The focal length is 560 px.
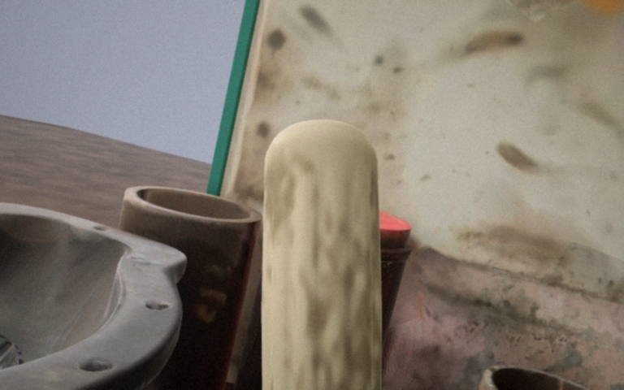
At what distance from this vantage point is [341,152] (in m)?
0.102

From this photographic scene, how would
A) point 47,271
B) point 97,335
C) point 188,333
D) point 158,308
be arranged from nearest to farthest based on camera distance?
1. point 97,335
2. point 158,308
3. point 47,271
4. point 188,333

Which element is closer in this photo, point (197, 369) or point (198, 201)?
point (197, 369)

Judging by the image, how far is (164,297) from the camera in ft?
1.107

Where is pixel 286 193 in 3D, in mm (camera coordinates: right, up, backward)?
(-5, 0, -101)

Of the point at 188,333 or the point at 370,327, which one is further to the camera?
the point at 188,333

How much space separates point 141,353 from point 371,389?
7.61 inches

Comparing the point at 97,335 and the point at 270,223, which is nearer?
the point at 270,223

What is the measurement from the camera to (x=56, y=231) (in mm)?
452

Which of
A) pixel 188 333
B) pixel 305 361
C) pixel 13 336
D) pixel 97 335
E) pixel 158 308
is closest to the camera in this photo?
pixel 305 361

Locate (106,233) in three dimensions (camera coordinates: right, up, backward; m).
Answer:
(-0.165, -0.031, -0.451)

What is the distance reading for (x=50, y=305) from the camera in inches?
17.23

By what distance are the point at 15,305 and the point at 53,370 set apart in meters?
0.248

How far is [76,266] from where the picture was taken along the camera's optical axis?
0.445m

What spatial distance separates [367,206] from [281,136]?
0.069ft

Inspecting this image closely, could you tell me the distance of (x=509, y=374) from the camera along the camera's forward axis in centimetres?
45.4

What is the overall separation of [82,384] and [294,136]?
6.55 inches

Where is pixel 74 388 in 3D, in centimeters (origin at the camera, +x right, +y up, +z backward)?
(-9.0, -7.4, -21.4)

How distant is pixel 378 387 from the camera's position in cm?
9.5

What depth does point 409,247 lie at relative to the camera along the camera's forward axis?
0.496 meters

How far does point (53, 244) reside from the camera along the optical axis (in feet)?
1.480

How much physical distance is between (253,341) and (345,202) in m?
0.418

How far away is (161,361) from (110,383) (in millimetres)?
43
